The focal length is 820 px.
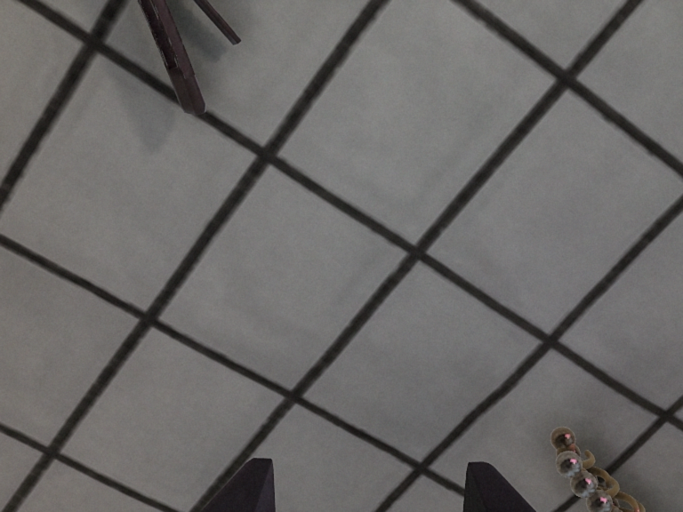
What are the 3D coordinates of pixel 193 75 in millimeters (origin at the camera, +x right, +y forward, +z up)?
(-27, 148, 33)

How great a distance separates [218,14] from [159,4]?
0.43 inches

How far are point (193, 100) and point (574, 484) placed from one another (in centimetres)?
11.5

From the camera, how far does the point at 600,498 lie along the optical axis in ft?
0.59

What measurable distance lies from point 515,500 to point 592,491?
0.10m

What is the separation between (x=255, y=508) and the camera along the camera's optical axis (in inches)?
3.59

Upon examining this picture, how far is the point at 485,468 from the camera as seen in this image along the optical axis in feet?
0.34

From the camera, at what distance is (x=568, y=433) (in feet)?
0.62

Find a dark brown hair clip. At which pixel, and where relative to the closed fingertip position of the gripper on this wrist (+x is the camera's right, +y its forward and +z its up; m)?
[176,61], offset (-0.033, 0.036, 0.067)

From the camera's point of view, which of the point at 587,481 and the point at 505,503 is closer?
the point at 505,503

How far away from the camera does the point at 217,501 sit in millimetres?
92

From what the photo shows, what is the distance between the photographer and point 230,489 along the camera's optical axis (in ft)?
0.32

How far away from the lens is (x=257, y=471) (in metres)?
0.10

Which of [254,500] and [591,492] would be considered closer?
[254,500]

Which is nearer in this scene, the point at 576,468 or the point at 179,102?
the point at 179,102

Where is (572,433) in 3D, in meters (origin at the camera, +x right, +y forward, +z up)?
(0.053, 0.189, -0.041)

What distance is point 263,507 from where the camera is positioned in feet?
0.32
